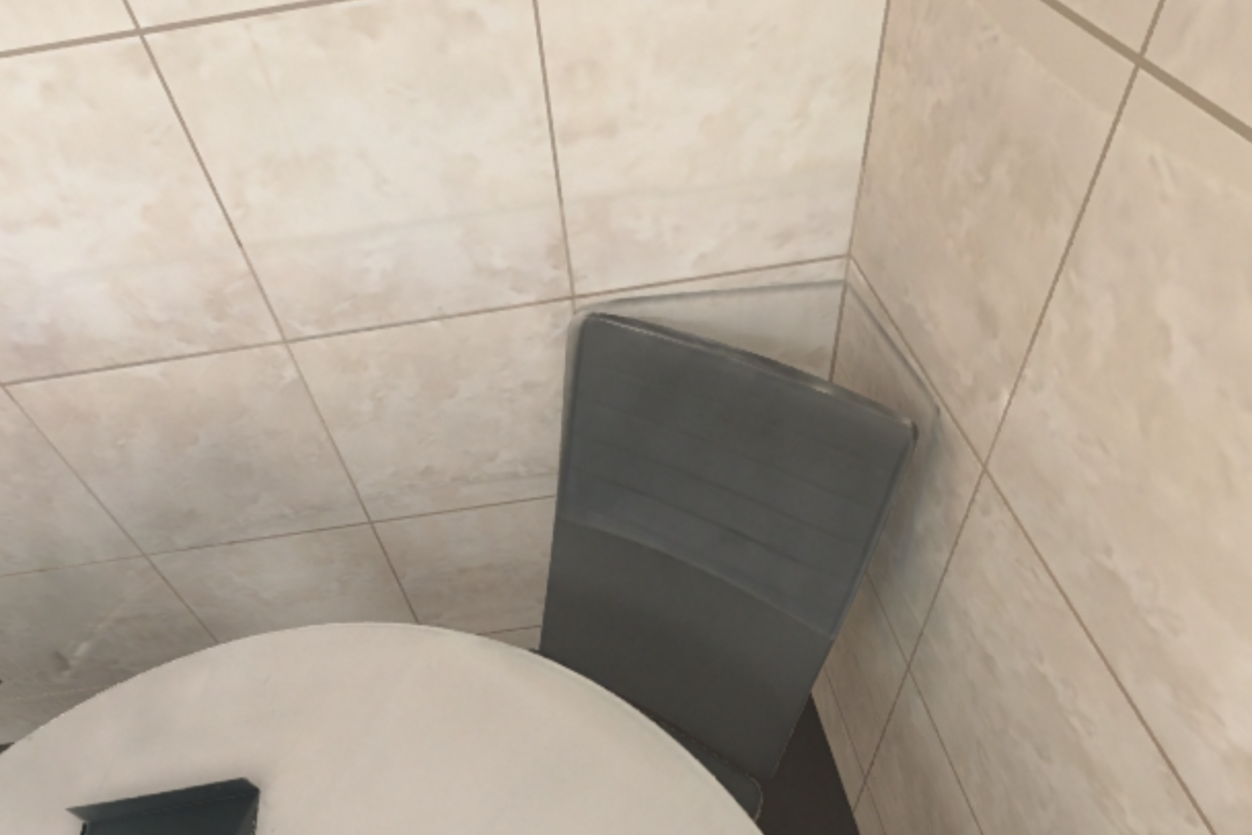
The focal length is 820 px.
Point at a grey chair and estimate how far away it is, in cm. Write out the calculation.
Pixel: (765, 511)
Edge pixels: (555, 503), (842, 622)
Size in pixels = √((842 - 555)² + (622 - 503)²) = 311 px
True size ≈ 40.2 cm
Distance from the camera = focal length · true size / size in pixels = 820 · 40.2 / 311 = 106.0 cm
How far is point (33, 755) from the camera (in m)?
0.879
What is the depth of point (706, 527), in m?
1.022
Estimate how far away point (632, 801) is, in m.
0.768
